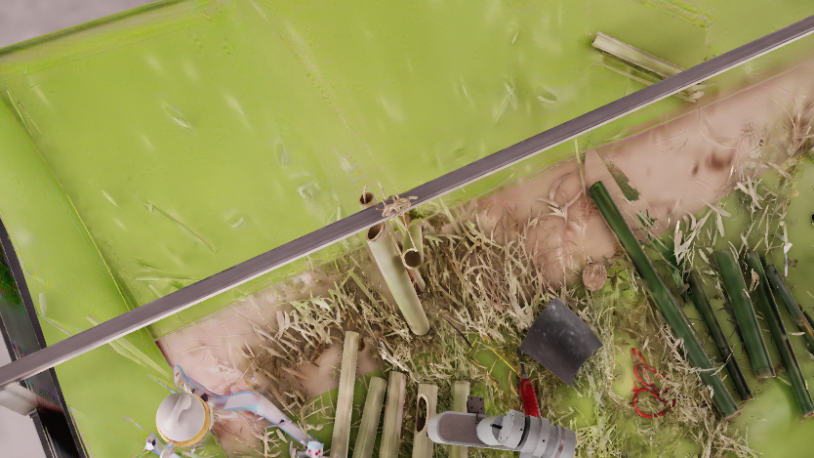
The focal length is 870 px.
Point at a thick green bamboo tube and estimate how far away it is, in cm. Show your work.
Position in the image: (747, 311)
Opposite edges: (723, 250), (765, 377)
Span in pixels = √((765 − 723)² + (377 − 250)²) = 134 px
Physical span ≈ 24.2 cm
Depth = focal length × physical span / span in pixels = 870 × 24.2 / 134 = 157.1 cm
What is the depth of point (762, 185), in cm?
176.0
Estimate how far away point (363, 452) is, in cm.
148.4
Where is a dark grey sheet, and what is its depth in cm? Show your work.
Position in the image: (562, 353)
Opposite edges: (535, 321), (586, 359)
Span in pixels = √((586 − 535)² + (359 − 321)²) = 64 px
Physical span ≈ 11.4 cm
Depth = focal length × physical span / span in pixels = 870 × 11.4 / 64 = 155.0 cm
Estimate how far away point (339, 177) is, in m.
1.691
